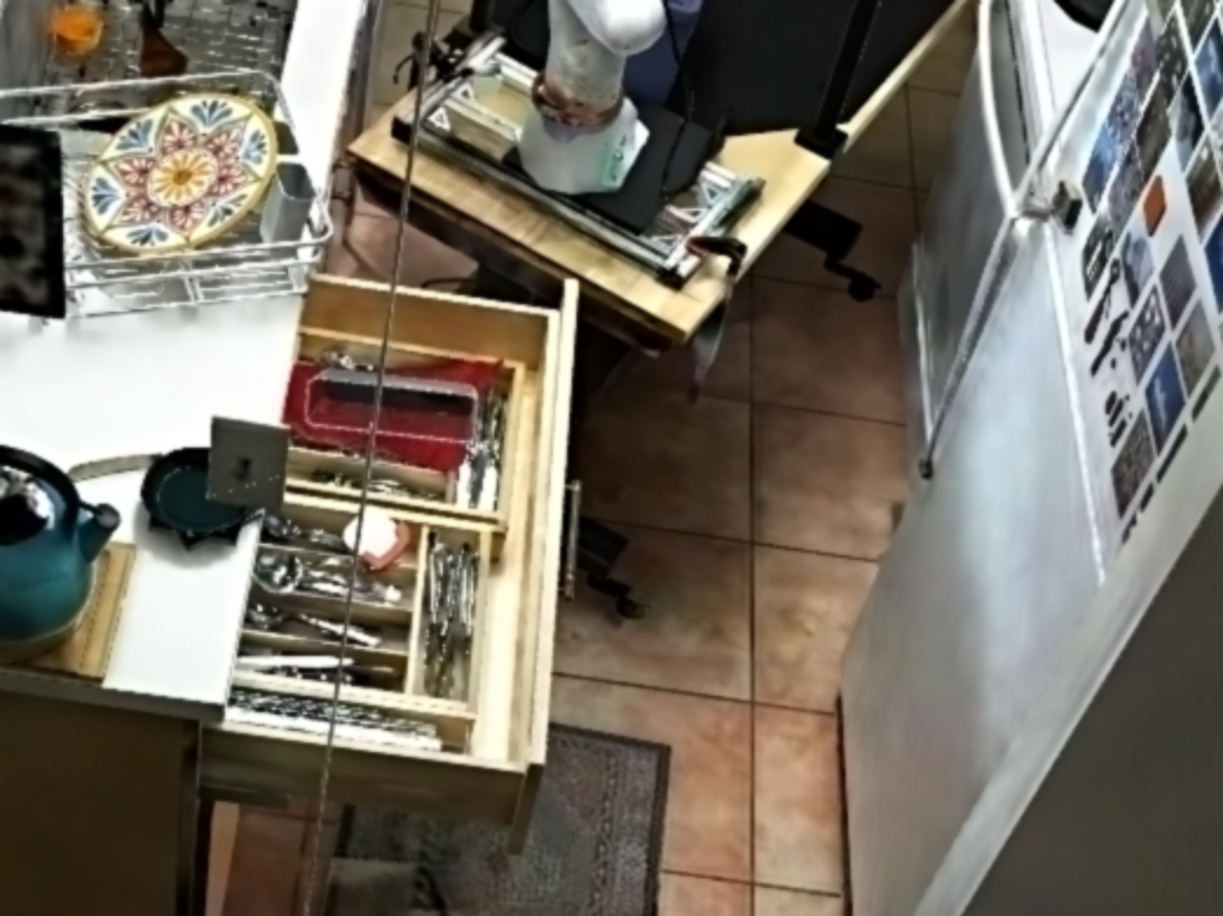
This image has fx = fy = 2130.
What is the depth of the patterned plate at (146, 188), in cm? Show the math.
True size ≈ 26.4 cm
Opposite edges: (88, 219), (273, 127)
Apparent size = sqrt((273 - 88)^2 + (219 - 127)^2) = 207 px
Distance from the camera = focal length * true size / apparent size = 2130 * 26.4 / 207 = 271.7 cm
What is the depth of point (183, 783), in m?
2.43
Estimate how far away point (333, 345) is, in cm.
289.6
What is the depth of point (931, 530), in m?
3.10
